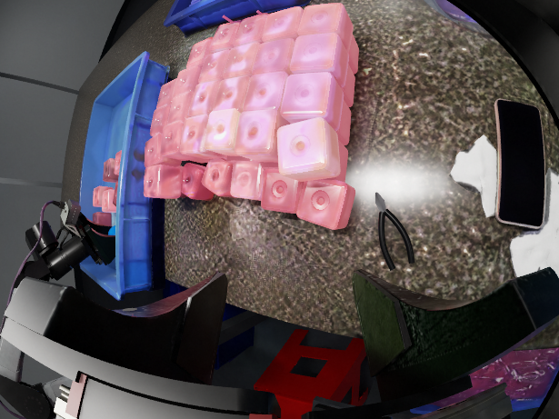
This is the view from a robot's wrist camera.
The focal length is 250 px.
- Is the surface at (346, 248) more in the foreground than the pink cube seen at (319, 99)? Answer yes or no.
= No
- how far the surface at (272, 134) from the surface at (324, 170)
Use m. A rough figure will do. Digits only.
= 0.07
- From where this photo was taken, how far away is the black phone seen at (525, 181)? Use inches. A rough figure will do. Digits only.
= 8
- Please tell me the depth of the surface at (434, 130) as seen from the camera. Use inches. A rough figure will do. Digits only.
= 10
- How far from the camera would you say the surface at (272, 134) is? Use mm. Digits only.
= 263
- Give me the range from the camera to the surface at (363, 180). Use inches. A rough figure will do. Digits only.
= 12
